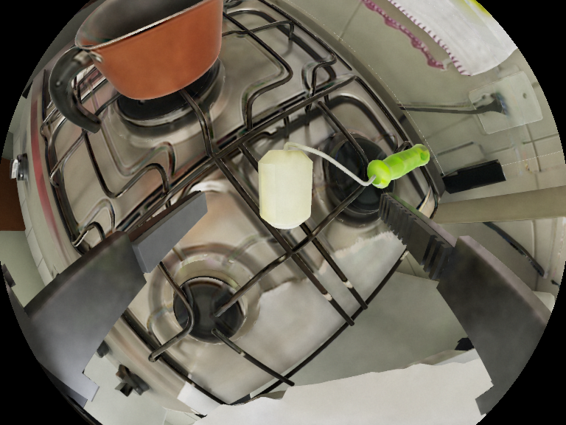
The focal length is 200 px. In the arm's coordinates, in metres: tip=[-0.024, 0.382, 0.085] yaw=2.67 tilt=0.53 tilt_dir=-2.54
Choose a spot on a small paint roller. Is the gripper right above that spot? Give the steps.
Small paint roller: at (279, 187)
Where the gripper would land: (281, 207)
Offset right in the image ~ -0.002 m
Offset up in the image ~ 0.011 m
Image right, in the arm's axes = (cos(yaw), sin(yaw)) = (cos(2.67), sin(2.67)) = (-0.891, 0.454)
Image up, in the arm's axes = (-sin(yaw), cos(yaw)) = (-0.454, -0.891)
Move = offset right * image right + offset up * image up = -0.002 * (-0.891, 0.454) + 0.011 * (-0.454, -0.891) = (-0.003, -0.011) m
New position = tip + move = (-0.024, 0.382) + (-0.003, -0.011) = (-0.027, 0.371) m
Distance to move = sqrt((-0.003)**2 + (-0.011)**2) = 0.011 m
Lined up (within 0.02 m)? 0.011 < 0.02, so yes
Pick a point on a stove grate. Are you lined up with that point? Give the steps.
Stove grate: at (287, 254)
Where the gripper would land: (281, 207)
Offset right in the image ~ 0.018 m
Offset up in the image ~ -0.037 m
Image right, in the arm's axes = (cos(yaw), sin(yaw)) = (cos(2.67), sin(2.67)) = (-0.891, 0.454)
Image up, in the arm's axes = (-sin(yaw), cos(yaw)) = (-0.454, -0.891)
Move = offset right * image right + offset up * image up = 0.018 * (-0.891, 0.454) + (-0.037) * (-0.454, -0.891) = (0.001, 0.041) m
New position = tip + move = (-0.024, 0.382) + (0.001, 0.041) = (-0.023, 0.423) m
Distance to move = sqrt(0.001**2 + 0.041**2) = 0.041 m
Lined up (within 0.02 m)? 0.041 >= 0.02, so no
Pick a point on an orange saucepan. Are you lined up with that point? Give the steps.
Orange saucepan: at (133, 49)
Where the gripper would land: (281, 207)
Offset right in the image ~ -0.117 m
Offset up in the image ~ 0.106 m
Image right, in the arm's axes = (cos(yaw), sin(yaw)) = (cos(2.67), sin(2.67)) = (-0.891, 0.454)
Image up, in the arm's axes = (-sin(yaw), cos(yaw)) = (-0.454, -0.891)
Move = offset right * image right + offset up * image up = -0.117 * (-0.891, 0.454) + 0.106 * (-0.454, -0.891) = (0.056, -0.148) m
New position = tip + move = (-0.024, 0.382) + (0.056, -0.148) = (0.032, 0.234) m
Distance to move = sqrt(0.056**2 + (-0.148)**2) = 0.158 m
Lined up (within 0.02 m)? 0.158 >= 0.02, so no
